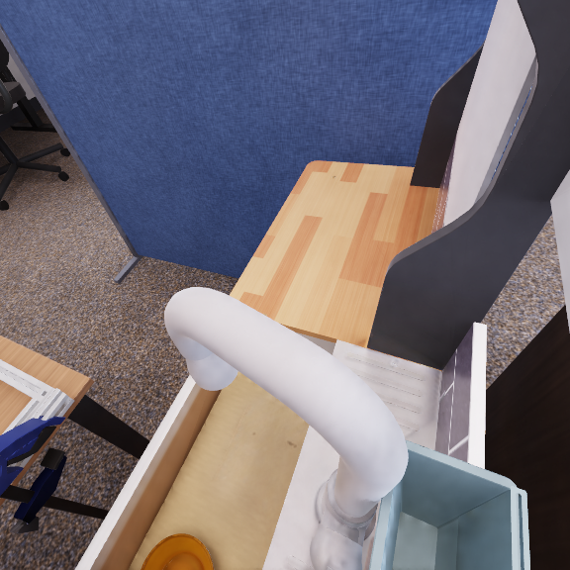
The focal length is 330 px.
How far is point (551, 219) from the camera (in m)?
1.146
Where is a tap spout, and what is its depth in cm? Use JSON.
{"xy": [328, 385], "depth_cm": 11.1}
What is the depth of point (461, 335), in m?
0.296
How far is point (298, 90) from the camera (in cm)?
60.7
